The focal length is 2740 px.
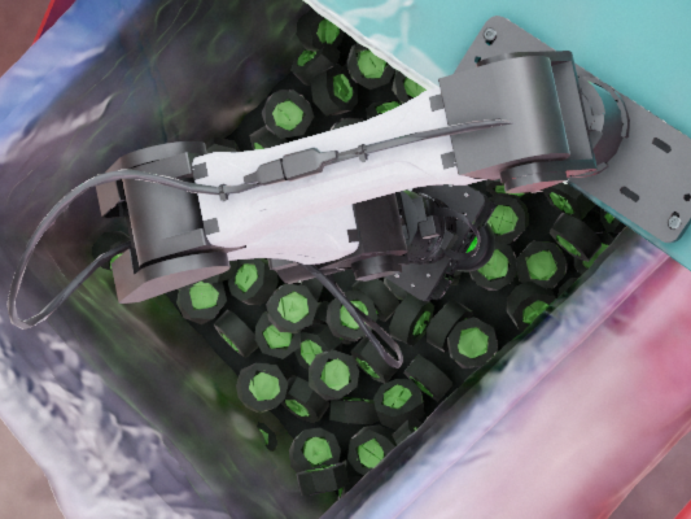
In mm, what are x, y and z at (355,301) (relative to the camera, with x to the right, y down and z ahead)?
(10, 40, 2628)

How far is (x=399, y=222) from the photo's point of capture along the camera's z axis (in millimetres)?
2126

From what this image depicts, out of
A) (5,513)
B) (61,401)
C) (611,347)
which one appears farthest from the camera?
(5,513)

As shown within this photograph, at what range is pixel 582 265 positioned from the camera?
254.5 centimetres

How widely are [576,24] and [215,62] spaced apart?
2.299ft

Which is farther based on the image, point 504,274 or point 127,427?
point 504,274

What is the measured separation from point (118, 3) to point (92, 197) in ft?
1.096

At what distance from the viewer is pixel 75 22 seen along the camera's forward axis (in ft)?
7.713

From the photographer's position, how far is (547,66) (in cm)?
180.1

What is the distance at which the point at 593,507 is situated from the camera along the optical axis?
230.7cm

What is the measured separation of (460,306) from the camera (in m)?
2.586

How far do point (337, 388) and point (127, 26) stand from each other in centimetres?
45.3

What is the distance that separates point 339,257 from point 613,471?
34.1 cm

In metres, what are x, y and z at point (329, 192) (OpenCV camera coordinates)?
(-0.010, -0.045, 1.842)

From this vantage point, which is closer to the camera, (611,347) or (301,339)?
(611,347)

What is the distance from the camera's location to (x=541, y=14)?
6.323ft

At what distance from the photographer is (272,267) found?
2191 mm
